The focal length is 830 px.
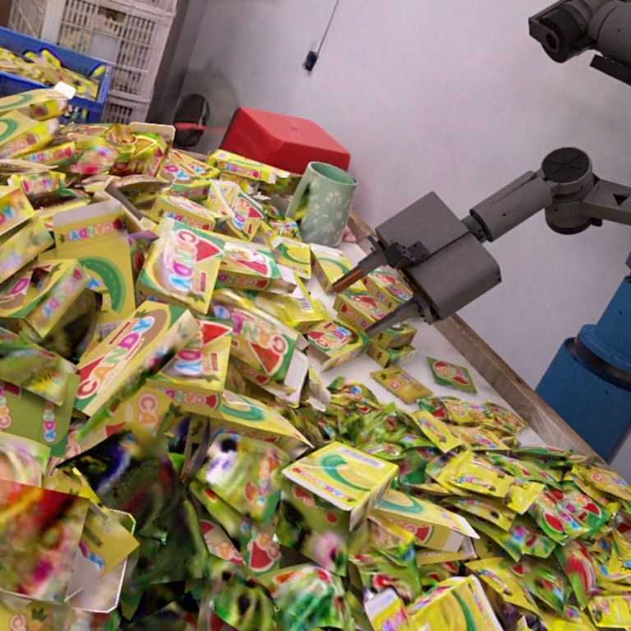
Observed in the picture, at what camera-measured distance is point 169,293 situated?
23.75 inches

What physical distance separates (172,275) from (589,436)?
0.879m

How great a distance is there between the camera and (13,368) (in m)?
0.495

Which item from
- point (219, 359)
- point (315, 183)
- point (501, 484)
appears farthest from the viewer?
point (315, 183)

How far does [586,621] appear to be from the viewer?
69.5 centimetres

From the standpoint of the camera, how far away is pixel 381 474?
63.9 centimetres

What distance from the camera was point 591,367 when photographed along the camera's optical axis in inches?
50.33

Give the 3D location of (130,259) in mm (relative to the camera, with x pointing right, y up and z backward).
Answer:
(-135, 41, -602)

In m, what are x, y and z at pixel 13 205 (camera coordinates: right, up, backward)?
(-0.200, 0.073, -0.549)

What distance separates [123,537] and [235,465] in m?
0.119

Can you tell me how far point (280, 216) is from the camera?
1.251 metres

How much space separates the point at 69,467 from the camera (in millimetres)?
477

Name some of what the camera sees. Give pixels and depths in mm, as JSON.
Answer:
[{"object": "yellow box", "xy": [261, 175], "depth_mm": 1260}, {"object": "green sachet", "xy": [447, 376], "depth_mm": 1012}]

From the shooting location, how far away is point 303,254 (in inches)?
45.38

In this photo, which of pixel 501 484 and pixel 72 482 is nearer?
pixel 72 482

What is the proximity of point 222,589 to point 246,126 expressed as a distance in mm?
1932

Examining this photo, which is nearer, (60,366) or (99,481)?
(99,481)

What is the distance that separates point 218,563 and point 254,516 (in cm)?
4.1
